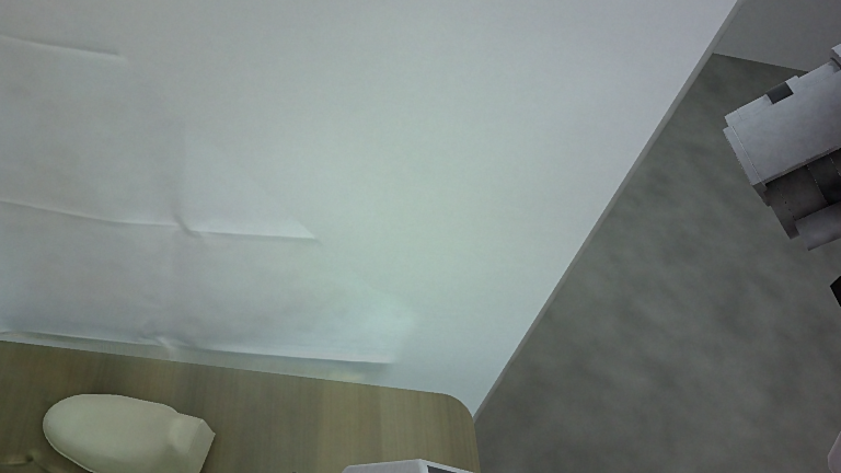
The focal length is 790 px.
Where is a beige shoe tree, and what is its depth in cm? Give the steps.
Location: (118, 448)
Edges: (45, 433), (215, 433)
Apparent size = 215 - 45 = 170 px
True size ≈ 14.9 cm
Depth = focal length × true size / apparent size = 790 × 14.9 / 170 = 69.2 cm
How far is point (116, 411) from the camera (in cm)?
72.0
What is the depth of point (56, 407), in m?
0.724
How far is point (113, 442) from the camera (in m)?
0.702
